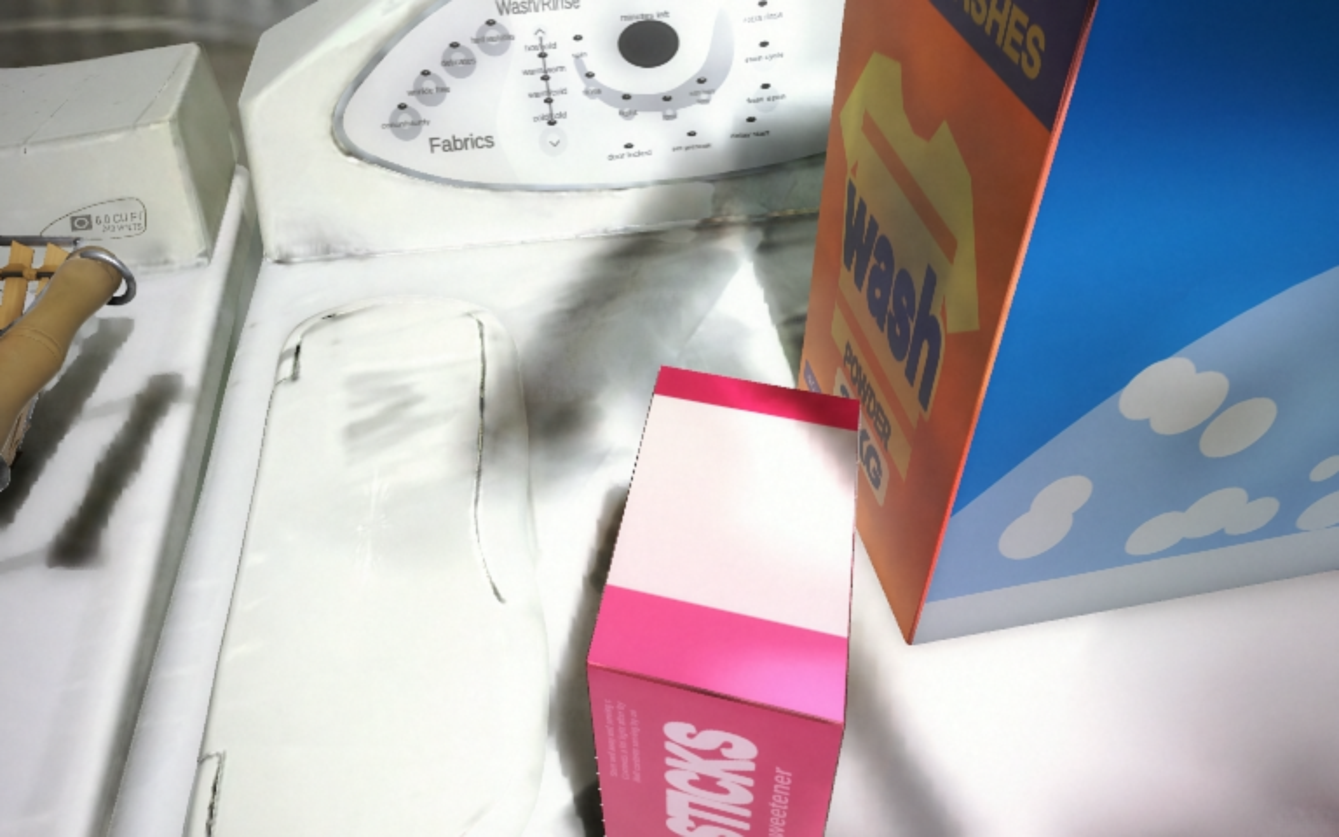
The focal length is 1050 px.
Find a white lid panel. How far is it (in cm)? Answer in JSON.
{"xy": [358, 689], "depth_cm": 39.5}
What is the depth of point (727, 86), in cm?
59.9
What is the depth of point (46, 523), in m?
0.48
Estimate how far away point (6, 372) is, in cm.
33.2
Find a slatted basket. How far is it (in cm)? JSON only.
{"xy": [72, 288], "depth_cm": 36.5}
